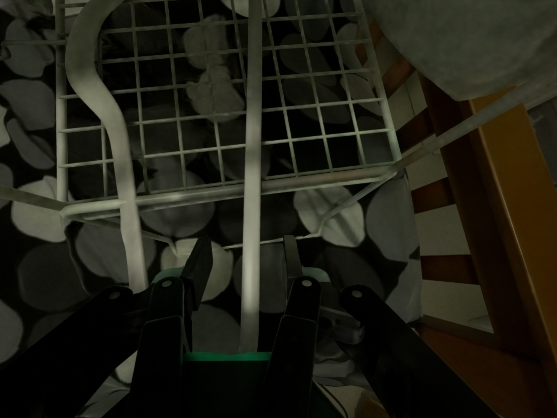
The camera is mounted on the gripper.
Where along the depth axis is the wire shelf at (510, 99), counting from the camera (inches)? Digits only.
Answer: 3.9
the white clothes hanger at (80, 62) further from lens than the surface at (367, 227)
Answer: no
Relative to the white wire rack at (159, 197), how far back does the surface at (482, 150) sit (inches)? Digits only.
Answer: 4.1
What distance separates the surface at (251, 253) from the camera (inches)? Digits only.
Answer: 5.6
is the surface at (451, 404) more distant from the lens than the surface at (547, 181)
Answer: no
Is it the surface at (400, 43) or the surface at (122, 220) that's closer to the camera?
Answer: surface at (122, 220)
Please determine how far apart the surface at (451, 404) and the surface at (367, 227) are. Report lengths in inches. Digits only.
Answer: 10.7
